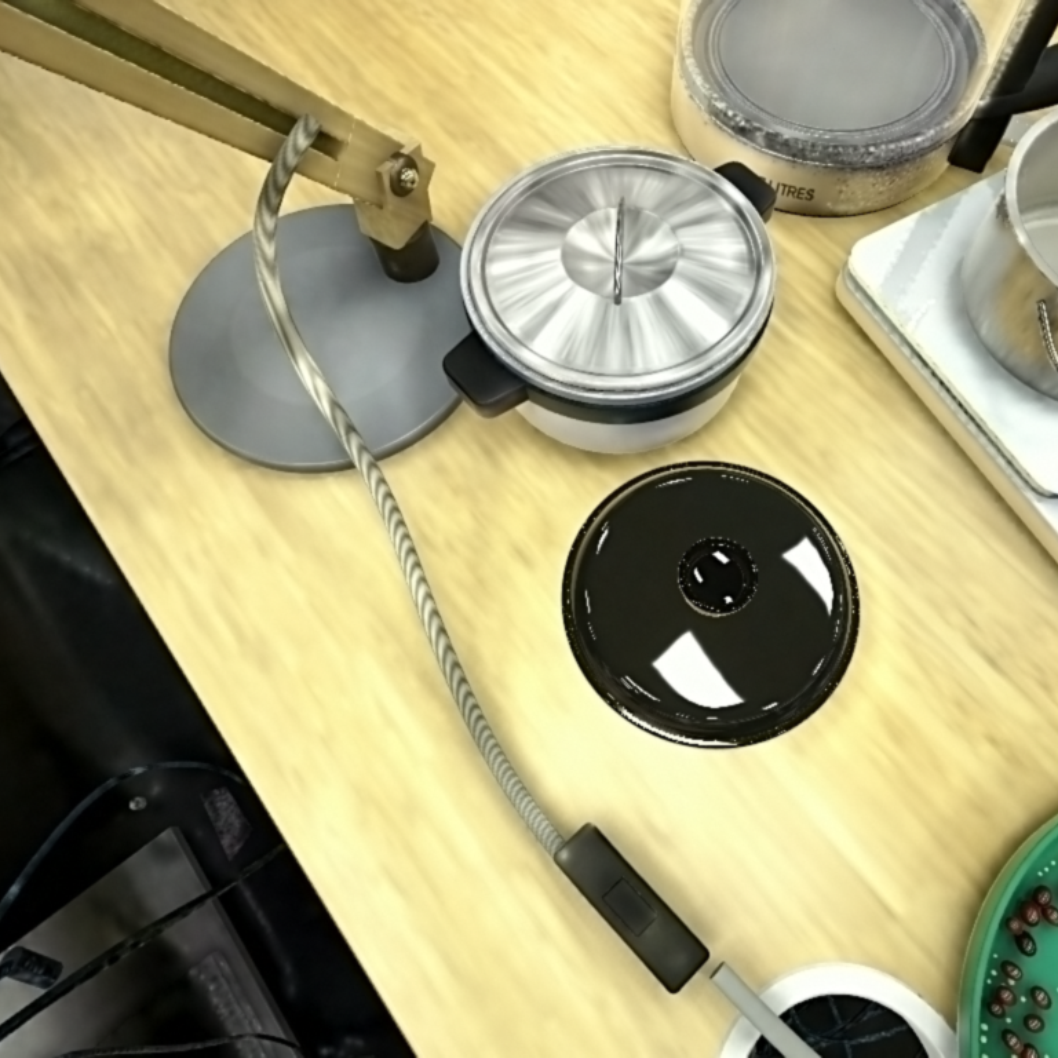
Quick check: width of the black round disc, in centimetres? A rough figure will do. Tell me briefly.
The black round disc is approximately 12 centimetres in width.
I'm about to grab the silver lid. How wide is it, in centimetres? A rough figure will do. Use a full sentence.
To grasp the silver lid, the gripper must open about 12 centimetres.
Find the depth of the black round disc. (Unit: centimetres) A rough figure will do. Use a full sentence.
The depth at the black round disc is 28 centimetres.
So how far is the grey round container near (597, 427) from the silver lid near (593, 248), in centimetres? A rough figure will do. Use a full sentence.
In the real scene, the grey round container near (597, 427) and the silver lid near (593, 248) are separated by 7 centimetres, point to point.
